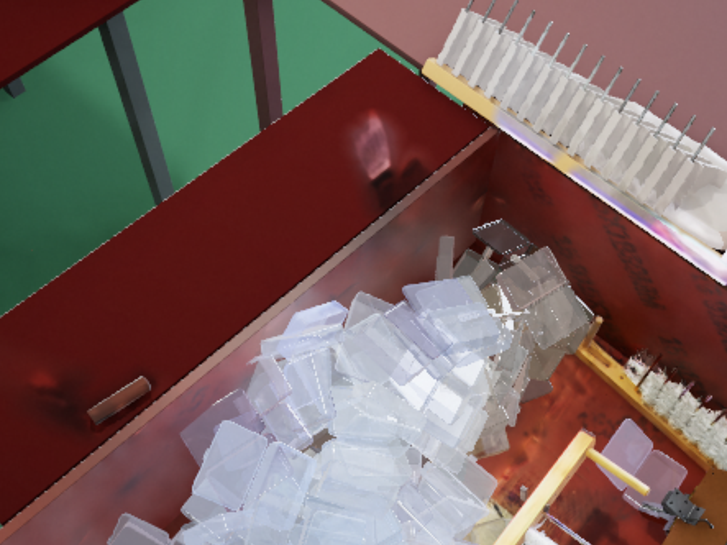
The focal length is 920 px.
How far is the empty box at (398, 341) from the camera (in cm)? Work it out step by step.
True span ≈ 8.7 cm
Opposite edges: (376, 316), (424, 369)
Apparent span = √((424 - 376)² + (369 - 316)²) = 72 px
Depth = focal length · true span / apparent span = 920 · 8.7 / 72 = 111.2 cm
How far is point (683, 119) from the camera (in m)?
1.305
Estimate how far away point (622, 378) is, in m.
1.385
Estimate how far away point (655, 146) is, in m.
1.184
